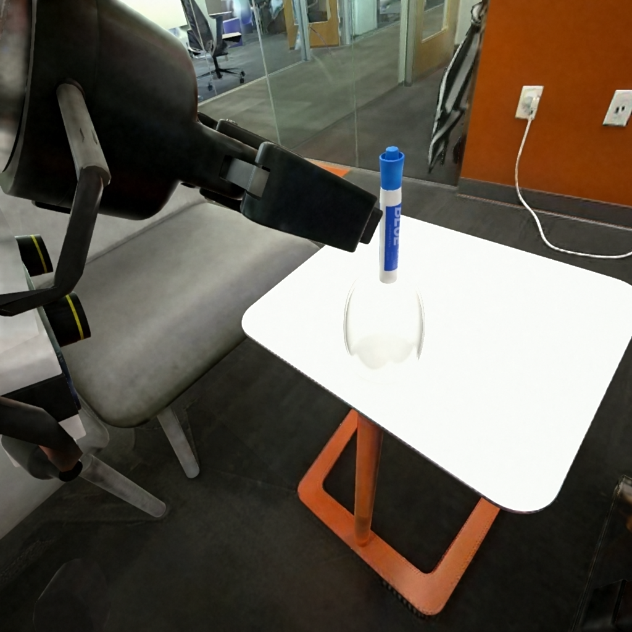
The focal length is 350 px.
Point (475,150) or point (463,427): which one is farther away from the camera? Point (475,150).
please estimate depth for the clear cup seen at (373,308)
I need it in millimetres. 328 mm.
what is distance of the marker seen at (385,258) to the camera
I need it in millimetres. 314 mm.
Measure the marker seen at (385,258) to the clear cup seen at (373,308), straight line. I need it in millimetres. 47 mm.
